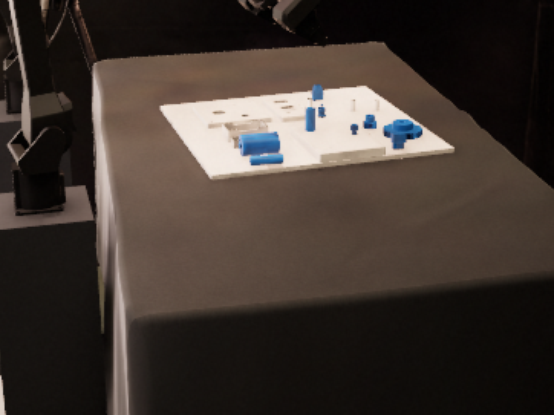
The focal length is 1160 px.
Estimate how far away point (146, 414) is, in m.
1.307
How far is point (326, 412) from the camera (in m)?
1.345
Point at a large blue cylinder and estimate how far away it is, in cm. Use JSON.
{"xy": [253, 143], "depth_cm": 175.2}
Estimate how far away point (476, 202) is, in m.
1.582
